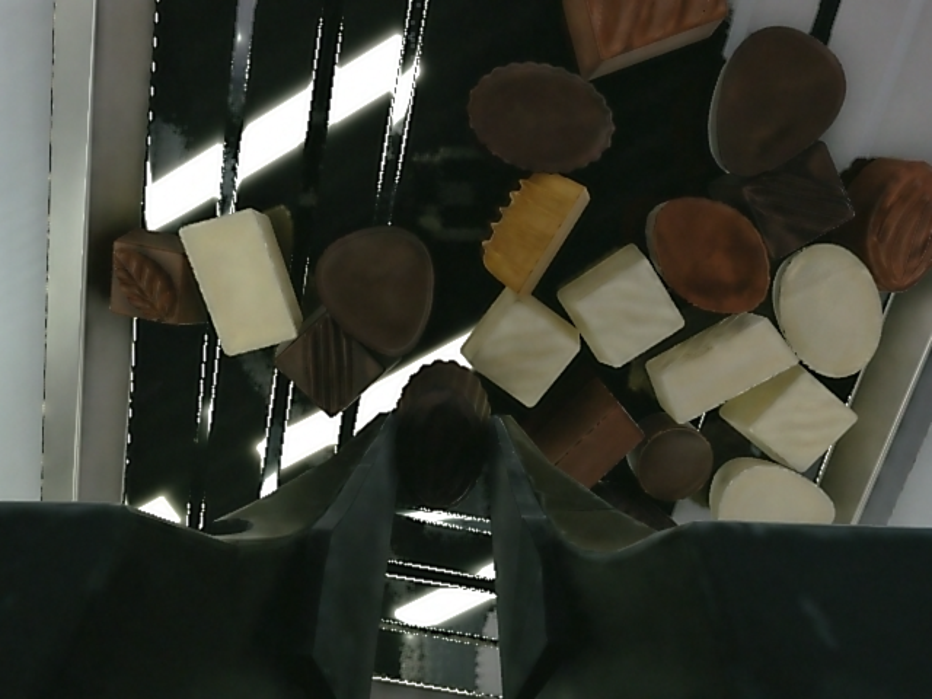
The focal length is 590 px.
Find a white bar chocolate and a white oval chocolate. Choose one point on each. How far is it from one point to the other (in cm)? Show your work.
White bar chocolate: pixel (235, 277), depth ~ 15.9 cm
White oval chocolate: pixel (826, 341), depth ~ 16.8 cm
Offset across the image ~ 16.6 cm
Depth offset = 16.8 - 15.9 = 0.9 cm
Distance = sqrt(offset across the image**2 + depth offset**2) = sqrt(16.6**2 + 0.9**2) = 16.6 cm
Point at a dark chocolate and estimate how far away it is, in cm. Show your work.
Location: (757, 123)
Opposite edges: (726, 59), (810, 143)
Size in pixels = sqrt((810 - 726)**2 + (143 - 59)**2) = 119 px
True size ~ 3.1 cm
Distance = focal length * true size / size in pixels = 590 * 3.1 / 119 = 15.4 cm
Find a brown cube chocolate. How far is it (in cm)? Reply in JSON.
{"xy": [160, 296], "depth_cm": 15.6}
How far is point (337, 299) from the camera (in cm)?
15.8
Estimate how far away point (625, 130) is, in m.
0.16
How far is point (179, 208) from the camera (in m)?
0.17
